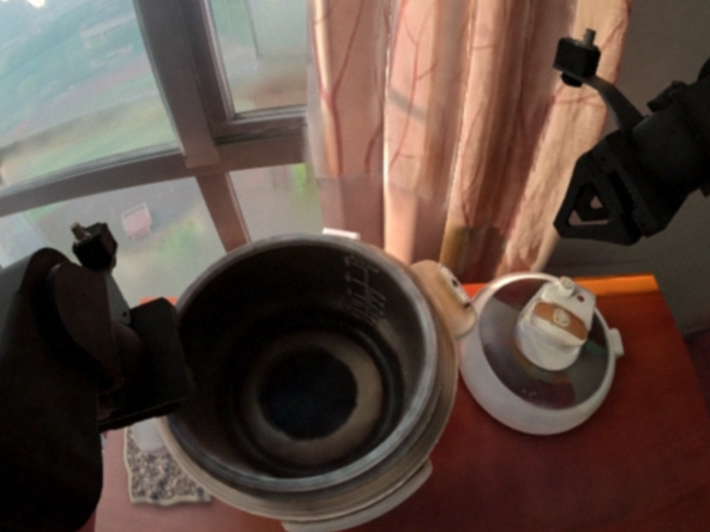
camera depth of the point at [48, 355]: 97 millimeters.
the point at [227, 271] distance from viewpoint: 353 millimeters.
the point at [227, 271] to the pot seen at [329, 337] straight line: 154 millimeters.
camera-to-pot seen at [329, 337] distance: 441 millimeters.
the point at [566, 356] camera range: 439 millimeters.
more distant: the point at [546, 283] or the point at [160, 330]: The point at [546, 283].
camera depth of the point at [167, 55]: 432 millimeters.
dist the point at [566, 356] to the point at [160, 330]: 482 millimeters.
